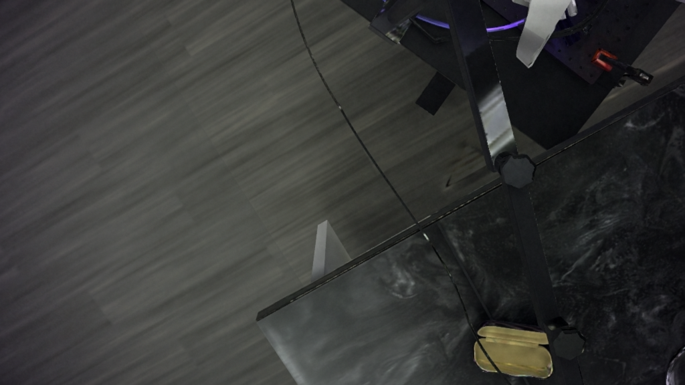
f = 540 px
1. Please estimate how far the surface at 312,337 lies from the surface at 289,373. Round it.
A string stretched from the surface at 312,337 to the surface at 289,373 would measure 4 ft.
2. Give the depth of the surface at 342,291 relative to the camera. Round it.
In this image, the depth of the surface at 342,291 is roughly 3 ft.
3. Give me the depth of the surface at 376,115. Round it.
The z-distance from the camera to the surface at 376,115 is 7 ft.
